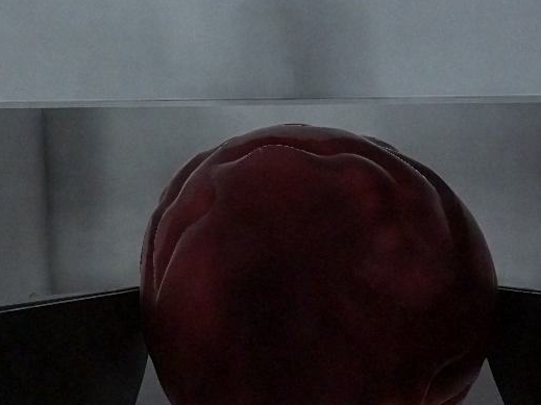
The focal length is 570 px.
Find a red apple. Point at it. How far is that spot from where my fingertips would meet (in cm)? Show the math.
Where the fingertips would meet: pixel (311, 304), depth ≈ 12.2 cm
Red apple: pixel (314, 315), depth ≈ 8.6 cm
Ahead = object depth - fingertip depth = 8.6 - 12.2 = -3.6 cm
Right of the fingertips ≈ -0.1 cm
Down from the fingertips ≈ -0.1 cm
Distance = √(ahead² + right² + down²) = √((-3.6)² + (-0.1)² + (-0.1)²) = 3.6 cm
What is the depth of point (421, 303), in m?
0.091
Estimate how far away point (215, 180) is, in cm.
9.9
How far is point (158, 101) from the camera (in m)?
0.159
